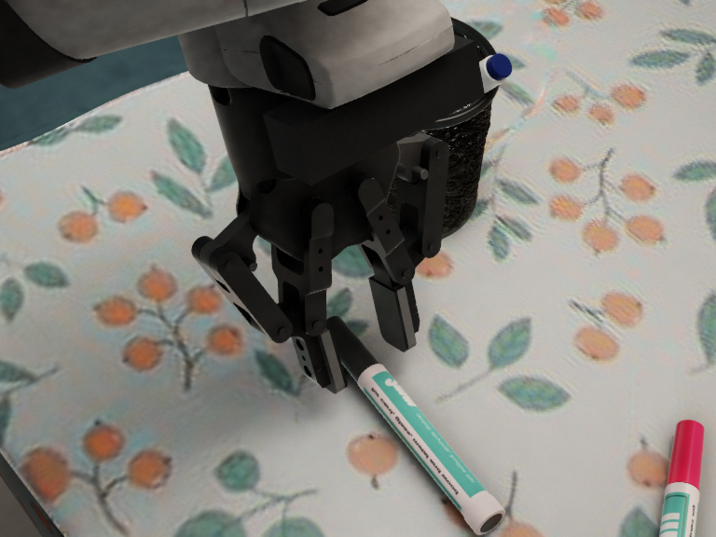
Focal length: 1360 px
In the real scene, the white teal marker at pixel (392, 397) and the spot at (331, 521) are separated by 6.9 cm, point to point.
In the real scene, the spot at (414, 512) and the spot at (562, 185) are separated by 23.6 cm, point to point.
In the real scene, the spot at (623, 254) and the spot at (459, 203) are separated by 9.7 cm, point to point.
In the real scene, the spot at (316, 78) and the spot at (283, 454) are separated by 22.4 cm, point to point.
Between the spot at (316, 78) and the white teal marker at pixel (392, 397), the one that lies farther from the camera is the white teal marker at pixel (392, 397).
